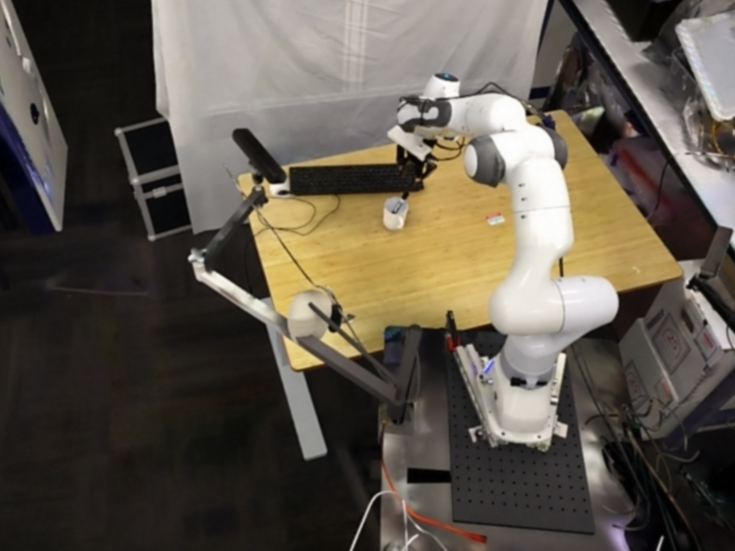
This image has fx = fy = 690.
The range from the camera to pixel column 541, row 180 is 1.38 m.
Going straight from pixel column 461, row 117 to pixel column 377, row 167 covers 0.74 m.
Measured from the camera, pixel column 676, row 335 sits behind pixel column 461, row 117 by 0.75 m.
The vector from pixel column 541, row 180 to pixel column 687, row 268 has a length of 1.15 m.
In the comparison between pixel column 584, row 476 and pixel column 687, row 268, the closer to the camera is pixel column 584, row 476.
